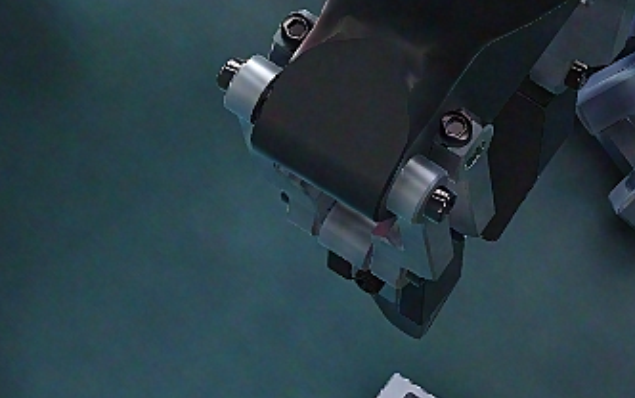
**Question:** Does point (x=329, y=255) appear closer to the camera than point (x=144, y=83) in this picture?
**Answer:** Yep.

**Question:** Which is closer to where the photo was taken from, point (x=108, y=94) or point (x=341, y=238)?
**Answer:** Point (x=341, y=238).

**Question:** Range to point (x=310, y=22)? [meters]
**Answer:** 0.730 meters.

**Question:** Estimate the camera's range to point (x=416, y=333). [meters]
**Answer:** 0.831 meters.

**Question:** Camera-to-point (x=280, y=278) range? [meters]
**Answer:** 0.913 meters.

